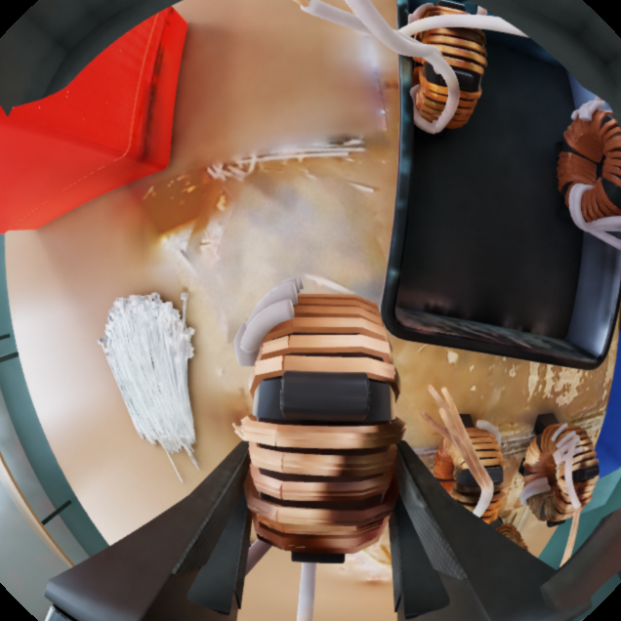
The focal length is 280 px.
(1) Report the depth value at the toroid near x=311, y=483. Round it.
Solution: approximately 6 cm
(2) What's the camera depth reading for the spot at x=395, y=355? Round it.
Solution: approximately 27 cm
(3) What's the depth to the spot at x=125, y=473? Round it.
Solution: approximately 41 cm
